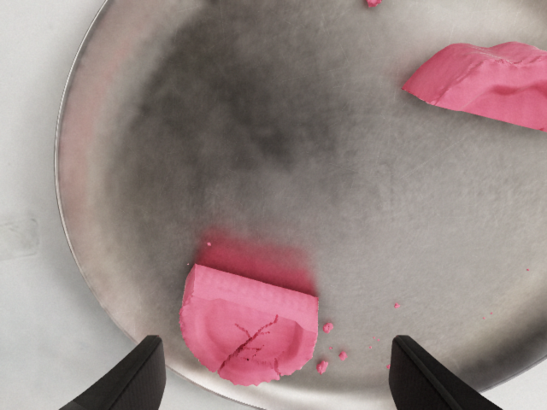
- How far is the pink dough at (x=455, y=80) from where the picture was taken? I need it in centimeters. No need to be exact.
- ~11 centimetres
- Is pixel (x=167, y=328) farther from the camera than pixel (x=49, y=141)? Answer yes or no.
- yes
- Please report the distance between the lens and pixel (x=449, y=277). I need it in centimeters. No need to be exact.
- ~18 centimetres
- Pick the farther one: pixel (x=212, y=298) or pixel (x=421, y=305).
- pixel (x=421, y=305)
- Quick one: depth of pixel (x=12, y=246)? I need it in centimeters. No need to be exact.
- ~18 centimetres
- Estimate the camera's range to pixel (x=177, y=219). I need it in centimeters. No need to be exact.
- ~17 centimetres
